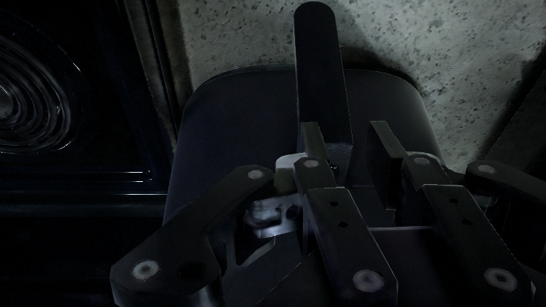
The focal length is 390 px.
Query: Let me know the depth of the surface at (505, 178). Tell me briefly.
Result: Looks like 11.6 centimeters.
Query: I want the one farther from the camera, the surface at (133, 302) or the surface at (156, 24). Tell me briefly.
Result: It's the surface at (156, 24).
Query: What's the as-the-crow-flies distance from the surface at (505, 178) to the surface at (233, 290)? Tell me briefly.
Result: I get 16.5 centimeters.
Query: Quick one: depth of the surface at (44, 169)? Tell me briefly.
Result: Depth: 42.0 centimeters.
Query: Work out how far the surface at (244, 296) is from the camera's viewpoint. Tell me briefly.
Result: Close to 22.8 centimeters.
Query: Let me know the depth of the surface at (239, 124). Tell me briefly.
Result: About 32.1 centimeters from the camera.
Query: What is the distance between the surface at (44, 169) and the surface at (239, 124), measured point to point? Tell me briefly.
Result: roughly 24.4 centimeters
